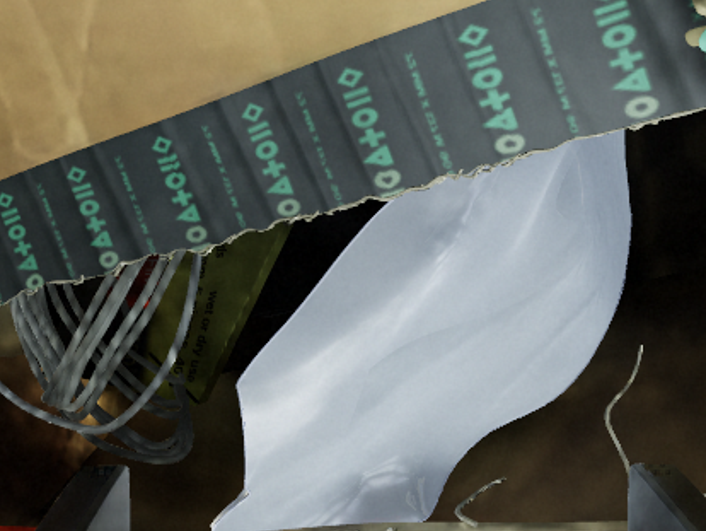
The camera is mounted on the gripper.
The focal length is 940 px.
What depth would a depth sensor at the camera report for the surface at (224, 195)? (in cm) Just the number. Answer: 25.4
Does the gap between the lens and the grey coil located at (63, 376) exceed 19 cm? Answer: Yes
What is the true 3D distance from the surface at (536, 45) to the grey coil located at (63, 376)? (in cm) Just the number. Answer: 23.6
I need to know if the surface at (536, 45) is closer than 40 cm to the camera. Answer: Yes
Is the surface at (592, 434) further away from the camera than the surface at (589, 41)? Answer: Yes
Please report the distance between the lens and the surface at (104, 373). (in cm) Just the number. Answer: 35.1
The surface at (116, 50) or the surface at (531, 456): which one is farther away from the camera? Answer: surface at (531, 456)
